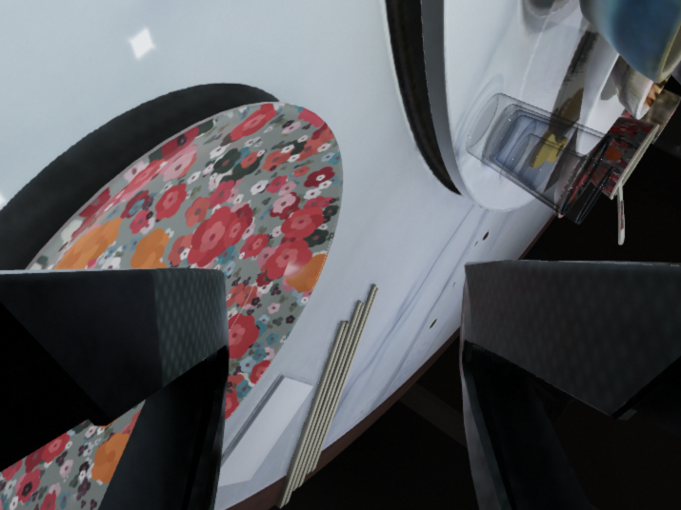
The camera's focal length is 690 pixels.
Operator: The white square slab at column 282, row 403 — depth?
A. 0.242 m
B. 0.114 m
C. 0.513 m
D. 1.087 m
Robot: C
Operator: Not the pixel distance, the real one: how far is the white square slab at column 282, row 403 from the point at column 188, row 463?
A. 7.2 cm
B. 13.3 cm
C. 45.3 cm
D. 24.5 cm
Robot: C
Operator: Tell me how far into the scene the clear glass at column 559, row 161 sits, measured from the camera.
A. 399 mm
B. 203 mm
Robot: A
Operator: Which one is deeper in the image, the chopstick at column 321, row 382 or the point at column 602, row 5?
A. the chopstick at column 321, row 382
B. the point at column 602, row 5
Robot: A
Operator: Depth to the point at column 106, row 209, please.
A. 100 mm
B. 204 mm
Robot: B
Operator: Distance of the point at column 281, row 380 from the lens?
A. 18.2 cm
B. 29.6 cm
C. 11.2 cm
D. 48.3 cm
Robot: D
